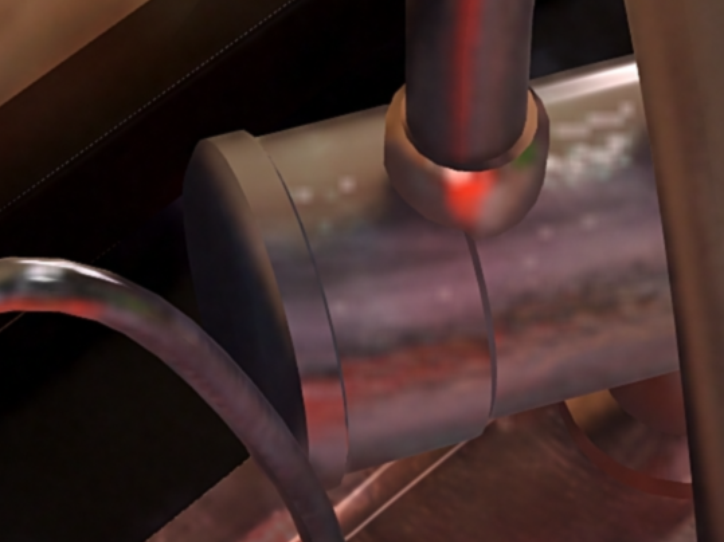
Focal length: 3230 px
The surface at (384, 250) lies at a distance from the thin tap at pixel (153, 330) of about 9.4 centimetres.
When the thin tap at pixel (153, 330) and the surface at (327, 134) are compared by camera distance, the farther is the surface at (327, 134).
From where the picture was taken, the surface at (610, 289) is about 57.4 centimetres away.
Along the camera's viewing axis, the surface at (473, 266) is 56.4 centimetres out.
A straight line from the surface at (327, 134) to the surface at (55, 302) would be 12.9 centimetres long.
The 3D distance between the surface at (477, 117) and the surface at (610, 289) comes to 4.9 centimetres.
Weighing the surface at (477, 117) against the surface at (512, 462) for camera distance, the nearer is the surface at (477, 117).
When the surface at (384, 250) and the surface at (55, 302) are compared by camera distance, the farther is the surface at (384, 250).
